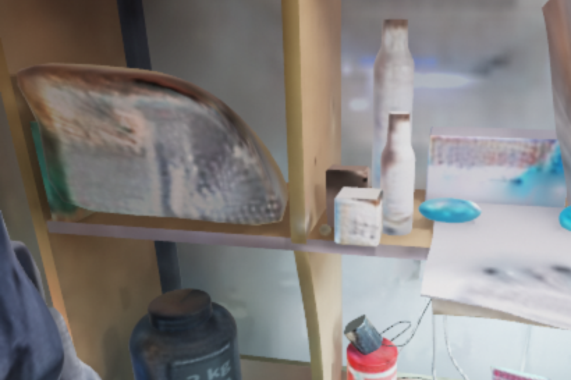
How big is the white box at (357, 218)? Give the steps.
Physical size ≈ 7.2 cm
Edge pixels: (357, 244), (359, 188)
Size in pixels = √((359 − 357)² + (244 − 188)²) = 56 px
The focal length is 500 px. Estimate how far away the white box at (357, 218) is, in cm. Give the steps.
Distance = focal length × physical size ÷ size in pixels = 500 × 7.2 ÷ 56 = 64.3 cm
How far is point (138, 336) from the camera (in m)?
0.814
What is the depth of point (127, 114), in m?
0.598
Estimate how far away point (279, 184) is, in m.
0.688
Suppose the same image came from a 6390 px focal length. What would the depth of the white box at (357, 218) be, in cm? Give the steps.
Distance = focal length × physical size ÷ size in pixels = 6390 × 7.2 ÷ 56 = 821.6 cm
